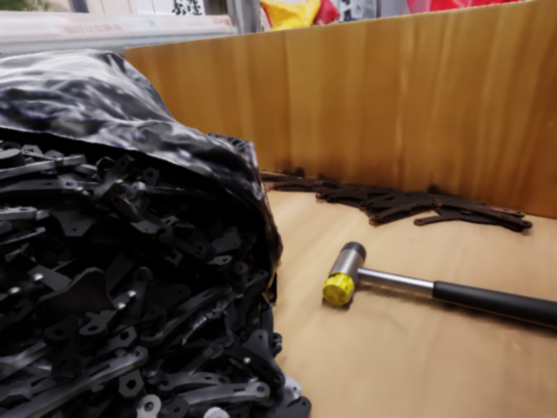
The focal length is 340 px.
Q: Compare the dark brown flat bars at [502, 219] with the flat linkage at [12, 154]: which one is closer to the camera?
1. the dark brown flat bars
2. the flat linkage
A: 2. the flat linkage
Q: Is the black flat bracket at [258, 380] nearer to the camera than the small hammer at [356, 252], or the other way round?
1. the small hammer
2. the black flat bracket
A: 2. the black flat bracket
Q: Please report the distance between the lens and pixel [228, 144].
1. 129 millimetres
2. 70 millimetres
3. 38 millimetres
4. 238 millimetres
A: 4. 238 millimetres
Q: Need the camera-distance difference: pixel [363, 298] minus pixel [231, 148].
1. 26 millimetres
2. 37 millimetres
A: 2. 37 millimetres
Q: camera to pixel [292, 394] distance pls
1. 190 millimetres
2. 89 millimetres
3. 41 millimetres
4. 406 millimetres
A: 1. 190 millimetres
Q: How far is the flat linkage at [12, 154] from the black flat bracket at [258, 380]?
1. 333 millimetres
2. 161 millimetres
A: 2. 161 millimetres
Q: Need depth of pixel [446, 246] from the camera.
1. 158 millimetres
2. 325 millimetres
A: 2. 325 millimetres
